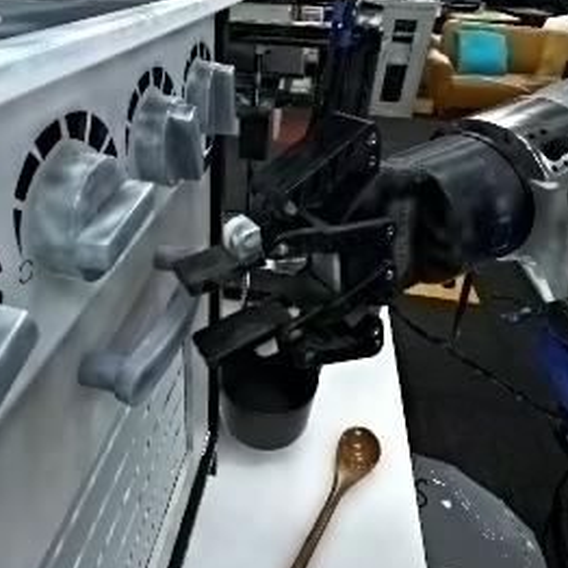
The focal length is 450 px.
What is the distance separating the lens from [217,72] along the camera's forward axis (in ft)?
0.763

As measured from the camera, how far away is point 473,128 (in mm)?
253

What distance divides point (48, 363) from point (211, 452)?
1.258 feet

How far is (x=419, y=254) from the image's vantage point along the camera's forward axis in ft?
0.820

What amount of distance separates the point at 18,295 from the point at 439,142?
216mm

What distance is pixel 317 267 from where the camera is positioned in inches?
9.46

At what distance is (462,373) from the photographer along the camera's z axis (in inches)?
77.34

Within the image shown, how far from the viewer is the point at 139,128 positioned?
0.571 feet

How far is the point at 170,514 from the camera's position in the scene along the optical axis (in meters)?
0.410

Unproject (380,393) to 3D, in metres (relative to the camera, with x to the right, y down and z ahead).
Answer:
(0.124, 0.134, 0.702)

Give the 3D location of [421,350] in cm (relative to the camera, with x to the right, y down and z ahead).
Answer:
(53.4, 21.3, 203.7)

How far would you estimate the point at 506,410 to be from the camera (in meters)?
1.854
